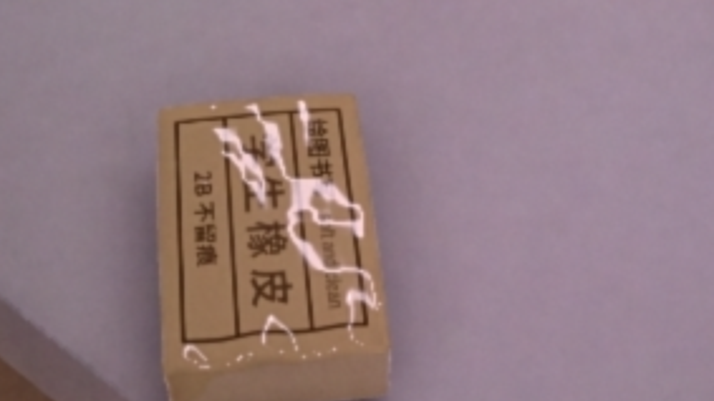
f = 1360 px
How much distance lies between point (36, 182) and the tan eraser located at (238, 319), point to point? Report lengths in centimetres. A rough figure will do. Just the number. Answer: 4
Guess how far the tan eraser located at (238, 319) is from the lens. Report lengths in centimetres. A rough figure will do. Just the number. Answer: 14
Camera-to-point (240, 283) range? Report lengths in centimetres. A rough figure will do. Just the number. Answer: 14
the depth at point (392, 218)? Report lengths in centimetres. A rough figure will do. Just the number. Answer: 16
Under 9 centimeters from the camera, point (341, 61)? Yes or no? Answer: No.
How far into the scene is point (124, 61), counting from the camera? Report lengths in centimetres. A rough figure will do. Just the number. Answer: 17
